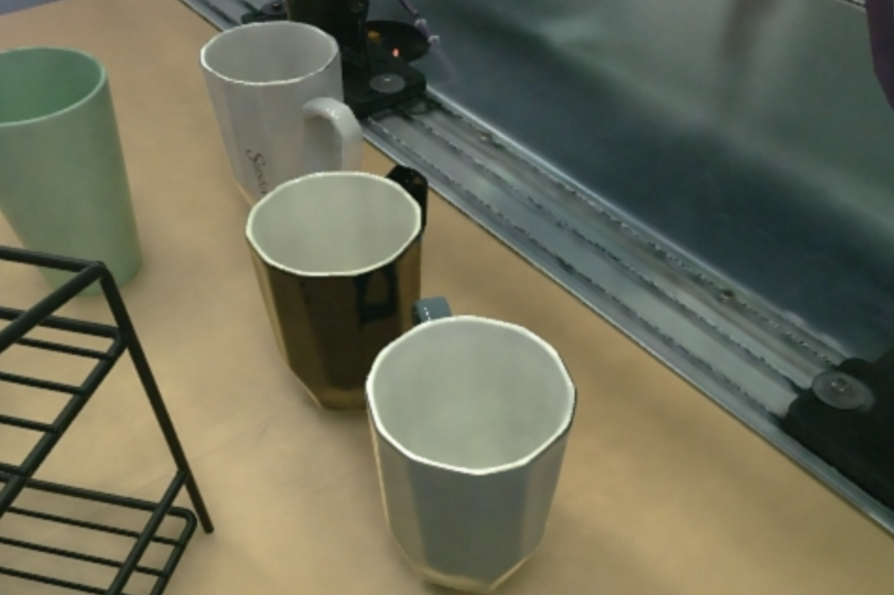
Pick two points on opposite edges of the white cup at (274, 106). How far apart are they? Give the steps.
True size ≈ 8.1 cm
Edge pixels: (217, 124), (341, 87)
Apparent size = √((341 − 217)² + (124 − 87)²) = 129 px
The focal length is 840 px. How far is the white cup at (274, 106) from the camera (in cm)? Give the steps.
Distance from the camera = focal length × true size ÷ apparent size = 840 × 8.1 ÷ 129 = 52.7 cm
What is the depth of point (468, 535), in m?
0.336
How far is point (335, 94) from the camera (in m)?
0.530
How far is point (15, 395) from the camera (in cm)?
47.3
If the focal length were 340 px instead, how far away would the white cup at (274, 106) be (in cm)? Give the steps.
Distance from the camera = focal length × true size ÷ apparent size = 340 × 8.1 ÷ 129 = 21.3 cm
